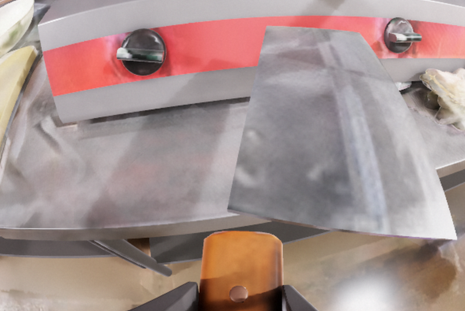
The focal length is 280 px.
Question: In the wrist-mounted camera's frame, is an up or a down shift needed to point at the stove knob at column 144, row 57?
A) up B) down
Answer: A

Question: am i left of the stove knob at column 144, row 57
A) Yes B) No
Answer: B

Question: Approach-axis distance from fingertips to the stove knob at column 144, row 57, please.
A) 16.8 centimeters B) 27.0 centimeters C) 6.6 centimeters D) 10.5 centimeters
Answer: A

